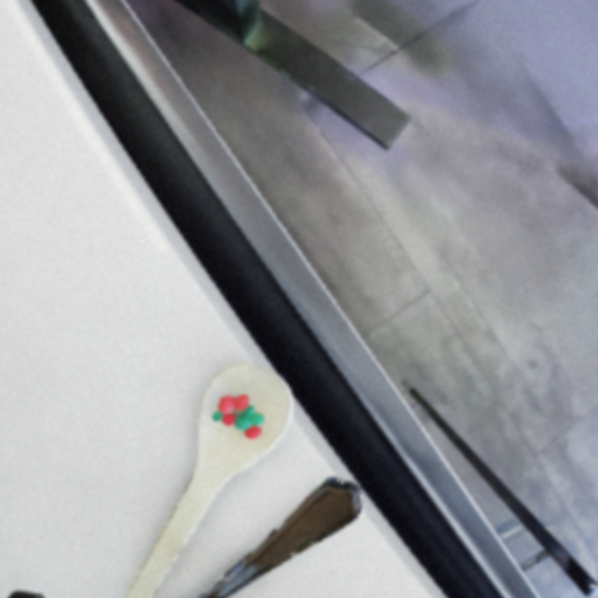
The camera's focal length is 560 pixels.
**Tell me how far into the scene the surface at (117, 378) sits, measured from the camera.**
Roughly 8.9 in

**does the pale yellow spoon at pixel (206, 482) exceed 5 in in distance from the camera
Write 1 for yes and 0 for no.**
1

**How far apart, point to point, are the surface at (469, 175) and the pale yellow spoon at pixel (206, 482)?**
Roughly 39.0 in

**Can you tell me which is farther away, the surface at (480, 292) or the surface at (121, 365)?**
The surface at (480, 292)

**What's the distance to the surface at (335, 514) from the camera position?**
Roughly 9.1 in

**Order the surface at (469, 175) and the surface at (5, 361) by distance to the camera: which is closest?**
The surface at (5, 361)

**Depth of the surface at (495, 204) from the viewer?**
Roughly 42.9 in

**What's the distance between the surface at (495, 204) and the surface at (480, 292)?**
Roughly 7.1 in

